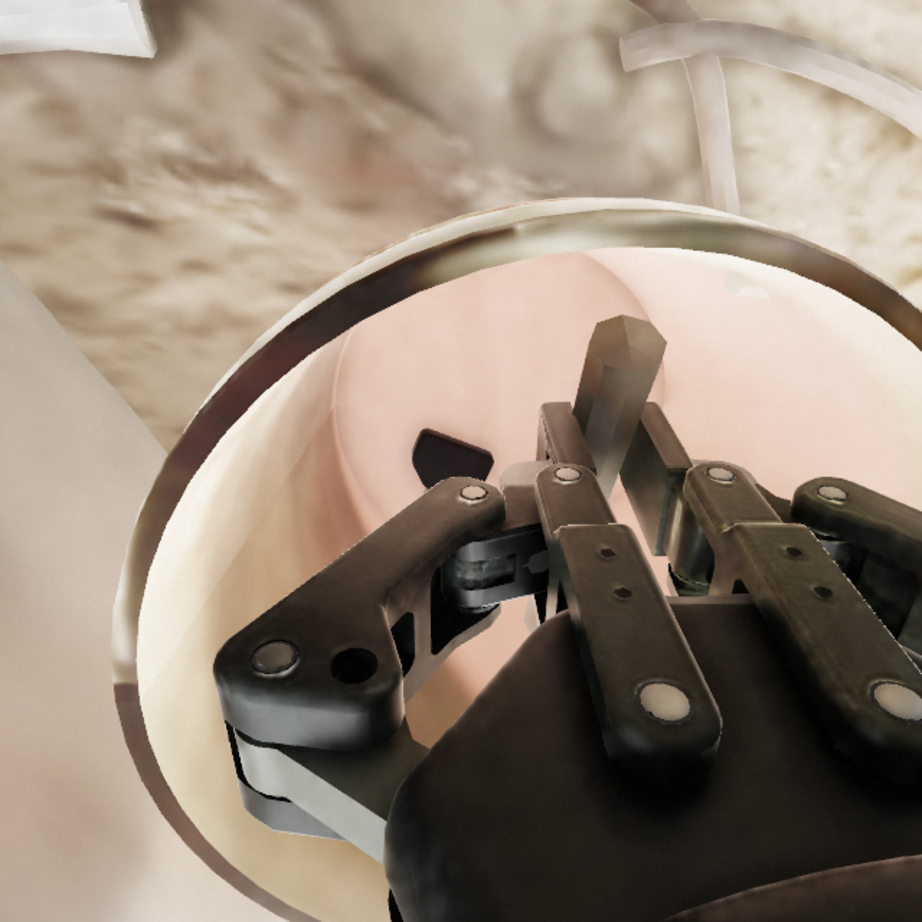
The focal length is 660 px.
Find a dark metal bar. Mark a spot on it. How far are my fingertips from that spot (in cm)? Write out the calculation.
Where the fingertips would meet: pixel (593, 436), depth ≈ 16.8 cm
Dark metal bar: pixel (614, 362), depth ≈ 13.2 cm
Forward = object depth - fingertip depth = 13.2 - 16.8 = -3.6 cm
Right of the fingertips ≈ -0.3 cm
Down from the fingertips ≈ -1.3 cm
Total distance = √(forward² + right² + down²) = √((-3.6)² + (-0.3)² + (-1.3)²) = 3.8 cm
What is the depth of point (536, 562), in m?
0.122
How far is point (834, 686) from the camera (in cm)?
7.4
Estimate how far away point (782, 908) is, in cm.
3.8
